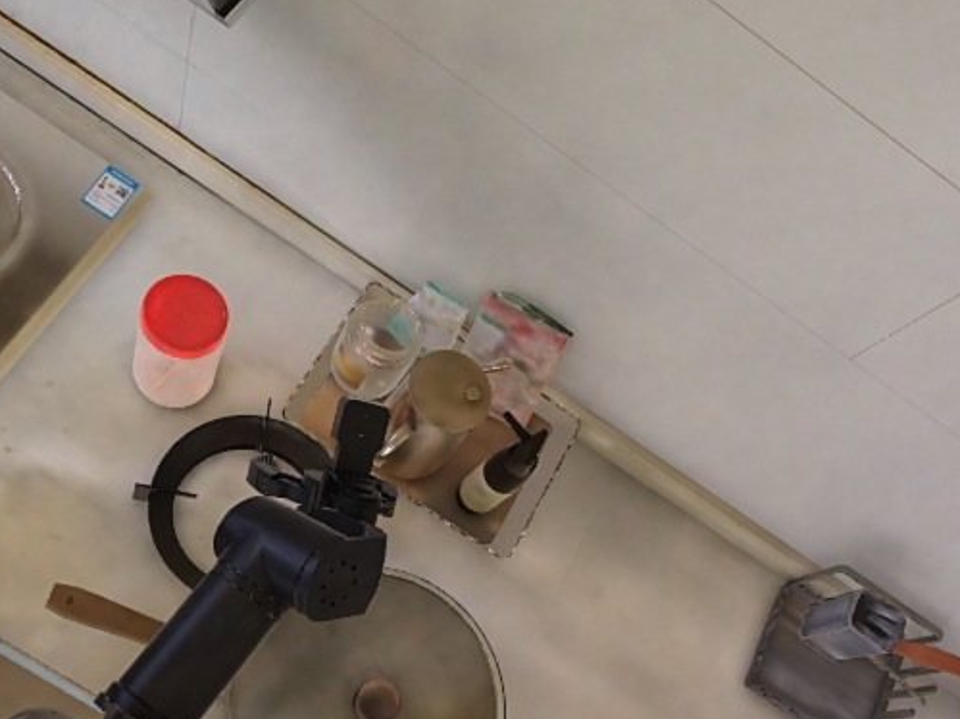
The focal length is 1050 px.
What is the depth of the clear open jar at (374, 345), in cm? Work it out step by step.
Real size ≈ 9.7 cm
Opposite edges: (342, 330), (411, 364)
Size in pixels = √((411 − 342)² + (364 − 330)²) = 77 px
Depth = focal length × real size ÷ size in pixels = 1050 × 9.7 ÷ 77 = 132.3 cm
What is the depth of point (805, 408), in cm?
124.1
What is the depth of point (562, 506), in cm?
146.8
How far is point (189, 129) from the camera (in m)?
1.363
